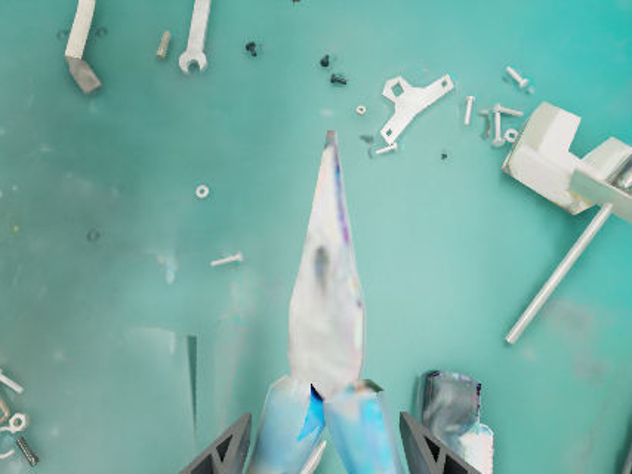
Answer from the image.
Operator: Which sits further from the lens, the white block at (575, 185) or the silver metal bracket at (407, 108)?
Robot: the silver metal bracket
Operator: Which sits further from the lens, the silver open end wrench at (185, 61) or the blue handled needle nose pliers at (364, 443)?
Robot: the silver open end wrench
Operator: Which sits further from the lens, point (515, 79) or point (358, 397)?
Robot: point (515, 79)
Operator: Which sits further from the lens, point (202, 57) or point (524, 328)?
Robot: point (202, 57)
Operator: how far away is point (347, 371) from the camera in this shot
Report lengths in mm.
Robot: ~106 mm
Operator: What is the depth value of point (344, 233), in mm?
Robot: ~115 mm
